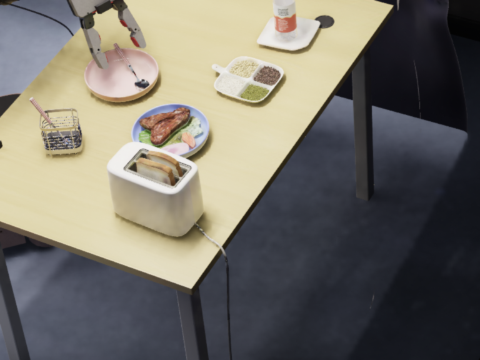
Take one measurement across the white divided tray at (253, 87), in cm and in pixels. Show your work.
True span ~ 19.0 cm
Edges: (211, 68), (274, 87)
Span in the image = sqrt((274 - 211)**2 + (87 - 68)**2) = 66 px
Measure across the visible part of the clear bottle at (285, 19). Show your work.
True span ~ 6.1 cm
Edges: (274, 21), (296, 19)
Span in the image = sqrt((296 - 274)**2 + (21 - 19)**2) = 22 px
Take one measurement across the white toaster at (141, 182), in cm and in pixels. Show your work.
True span ~ 26.4 cm
Edges: (106, 169), (203, 207)
Span in the image = sqrt((203 - 106)**2 + (207 - 169)**2) = 104 px
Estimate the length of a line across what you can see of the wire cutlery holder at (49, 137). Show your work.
True span ~ 12.1 cm
Edges: (59, 108), (62, 154)
Span in the image = sqrt((62 - 59)**2 + (154 - 108)**2) = 46 px
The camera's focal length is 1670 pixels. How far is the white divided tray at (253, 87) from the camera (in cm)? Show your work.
Depth = focal length * true span / span in the image = 1670 * 19.0 / 66 = 480.8 cm
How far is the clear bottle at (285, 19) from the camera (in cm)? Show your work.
Depth = focal length * true span / span in the image = 1670 * 6.1 / 22 = 463.0 cm
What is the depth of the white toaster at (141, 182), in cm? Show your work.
Depth = focal length * true span / span in the image = 1670 * 26.4 / 104 = 423.9 cm
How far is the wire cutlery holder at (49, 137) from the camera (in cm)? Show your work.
Depth = focal length * true span / span in the image = 1670 * 12.1 / 46 = 439.3 cm
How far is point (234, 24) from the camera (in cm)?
480.5
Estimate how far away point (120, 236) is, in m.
4.233
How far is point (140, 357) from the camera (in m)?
4.887
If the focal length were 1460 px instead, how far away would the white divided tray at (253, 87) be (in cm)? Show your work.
Depth = focal length * true span / span in the image = 1460 * 19.0 / 66 = 420.3 cm
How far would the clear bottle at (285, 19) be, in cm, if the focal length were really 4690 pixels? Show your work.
Depth = focal length * true span / span in the image = 4690 * 6.1 / 22 = 1300.4 cm
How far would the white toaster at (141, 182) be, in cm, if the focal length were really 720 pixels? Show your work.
Depth = focal length * true span / span in the image = 720 * 26.4 / 104 = 182.8 cm
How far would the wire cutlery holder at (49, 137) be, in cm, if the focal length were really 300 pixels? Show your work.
Depth = focal length * true span / span in the image = 300 * 12.1 / 46 = 78.9 cm
